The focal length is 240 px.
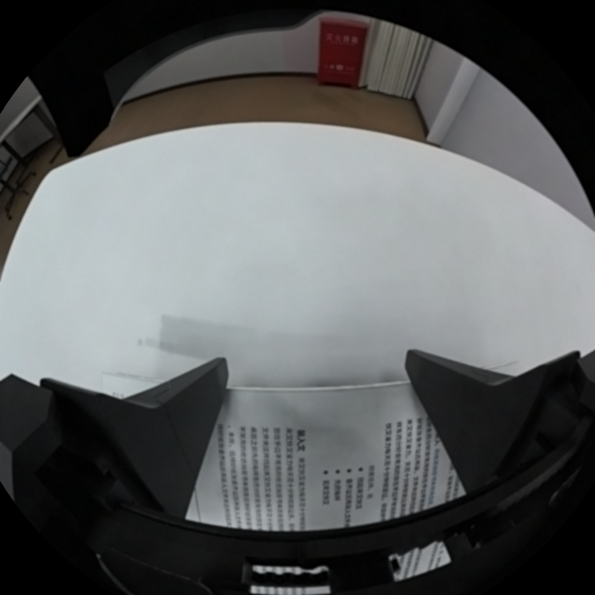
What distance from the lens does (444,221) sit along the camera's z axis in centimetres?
18.9

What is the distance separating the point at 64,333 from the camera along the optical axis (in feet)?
0.531

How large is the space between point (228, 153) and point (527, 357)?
36.6cm

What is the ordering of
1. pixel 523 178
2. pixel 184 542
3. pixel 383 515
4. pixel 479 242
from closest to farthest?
pixel 184 542 < pixel 383 515 < pixel 479 242 < pixel 523 178

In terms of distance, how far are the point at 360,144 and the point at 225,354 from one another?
0.241m

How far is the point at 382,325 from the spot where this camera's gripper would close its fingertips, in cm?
7.7

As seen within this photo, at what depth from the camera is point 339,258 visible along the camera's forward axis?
0.585ft

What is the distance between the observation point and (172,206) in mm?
195

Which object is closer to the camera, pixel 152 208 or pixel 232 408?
pixel 232 408

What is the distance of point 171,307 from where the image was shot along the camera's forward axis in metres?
0.169

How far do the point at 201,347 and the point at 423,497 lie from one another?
0.561ft

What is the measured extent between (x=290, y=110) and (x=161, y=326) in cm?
163.6

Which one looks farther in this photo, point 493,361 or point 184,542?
point 493,361

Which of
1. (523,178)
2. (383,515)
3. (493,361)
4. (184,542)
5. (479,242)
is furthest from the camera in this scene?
(523,178)

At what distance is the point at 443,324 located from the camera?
0.538 feet

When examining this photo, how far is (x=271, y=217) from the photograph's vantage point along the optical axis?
0.189m

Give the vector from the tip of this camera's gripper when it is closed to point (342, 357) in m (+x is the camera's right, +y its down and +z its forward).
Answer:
(0.020, 0.009, 0.051)

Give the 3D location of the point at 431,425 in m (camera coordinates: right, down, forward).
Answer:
(0.066, 0.063, 0.095)

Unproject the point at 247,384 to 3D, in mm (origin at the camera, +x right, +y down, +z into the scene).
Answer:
(-34, 60, 154)

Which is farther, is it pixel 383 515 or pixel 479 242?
pixel 479 242

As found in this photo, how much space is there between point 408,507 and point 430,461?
0.095 ft

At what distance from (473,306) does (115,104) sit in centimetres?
22.7

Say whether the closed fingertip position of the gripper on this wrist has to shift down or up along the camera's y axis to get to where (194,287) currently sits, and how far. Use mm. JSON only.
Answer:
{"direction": "up", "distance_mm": 40}

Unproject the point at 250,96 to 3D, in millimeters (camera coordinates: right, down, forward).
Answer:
(-342, -1467, 1308)

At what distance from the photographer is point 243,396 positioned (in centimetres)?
10.3

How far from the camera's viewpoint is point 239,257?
179 millimetres

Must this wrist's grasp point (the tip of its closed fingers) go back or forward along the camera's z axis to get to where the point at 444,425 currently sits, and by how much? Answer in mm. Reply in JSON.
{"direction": "back", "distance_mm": 35}
